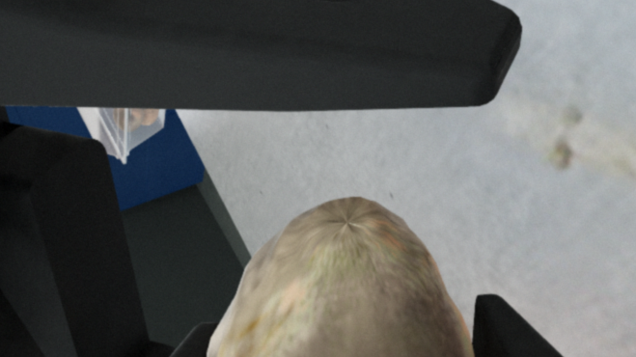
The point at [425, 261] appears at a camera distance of eight centimetres.
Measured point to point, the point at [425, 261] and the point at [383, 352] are one centimetre apart.
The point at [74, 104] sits seven centimetres from the camera.
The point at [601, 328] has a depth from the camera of thirty-nine centimetres.
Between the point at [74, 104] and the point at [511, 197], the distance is thirty-six centimetres.
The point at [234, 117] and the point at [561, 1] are forty centimetres apart.
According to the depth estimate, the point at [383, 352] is eight centimetres from the camera.
